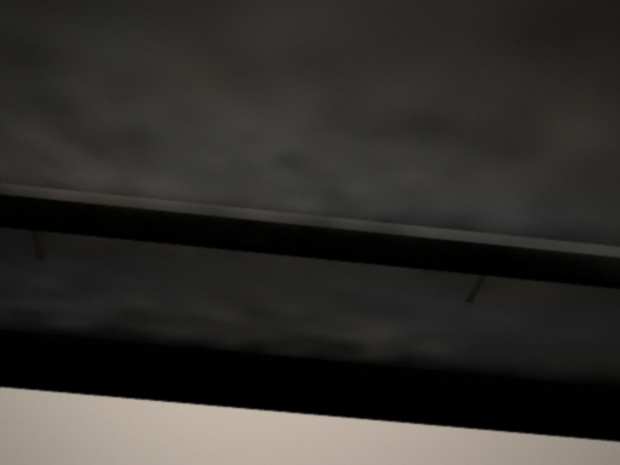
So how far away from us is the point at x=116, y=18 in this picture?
The z-distance from the camera to the point at x=116, y=18 is 227 cm.
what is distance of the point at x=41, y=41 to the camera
The point at x=41, y=41 is at a depth of 235 cm.
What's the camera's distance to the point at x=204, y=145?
In camera coordinates, the point at x=204, y=145 has a depth of 266 cm.
